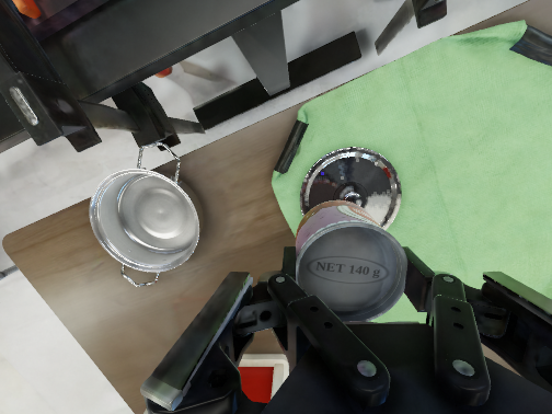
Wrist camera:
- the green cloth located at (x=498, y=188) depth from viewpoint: 22.9 cm
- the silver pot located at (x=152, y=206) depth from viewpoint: 26.5 cm
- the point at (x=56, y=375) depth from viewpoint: 132.9 cm
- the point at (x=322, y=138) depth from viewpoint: 23.3 cm
